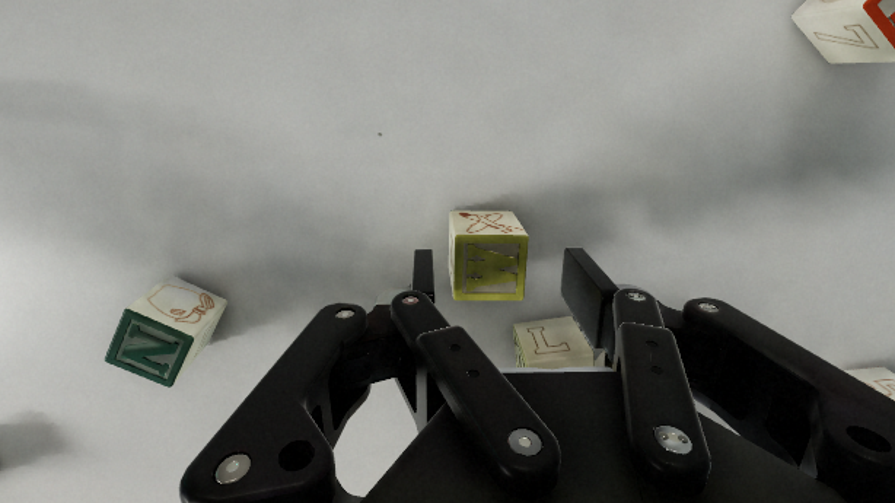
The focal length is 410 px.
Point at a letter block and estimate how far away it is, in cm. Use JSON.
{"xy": [481, 258], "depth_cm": 16.6}
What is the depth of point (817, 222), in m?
0.199
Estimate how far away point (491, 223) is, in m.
0.174
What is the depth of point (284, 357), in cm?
9.5
